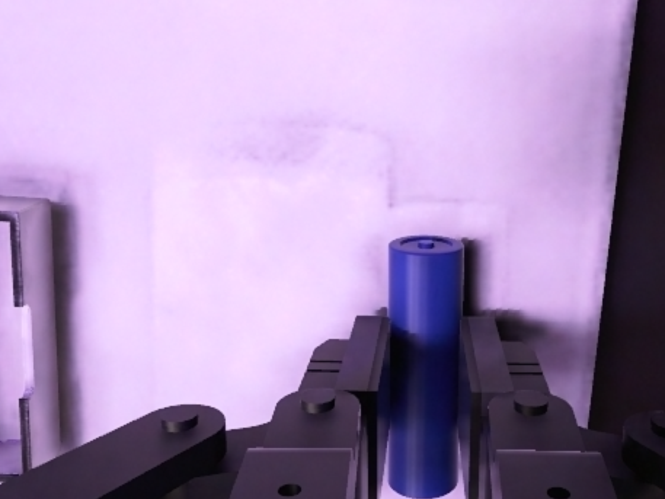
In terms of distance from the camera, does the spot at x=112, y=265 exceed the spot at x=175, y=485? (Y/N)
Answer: Y
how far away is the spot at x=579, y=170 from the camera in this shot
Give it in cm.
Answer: 15.3
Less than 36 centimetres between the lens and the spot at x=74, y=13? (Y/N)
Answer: Y
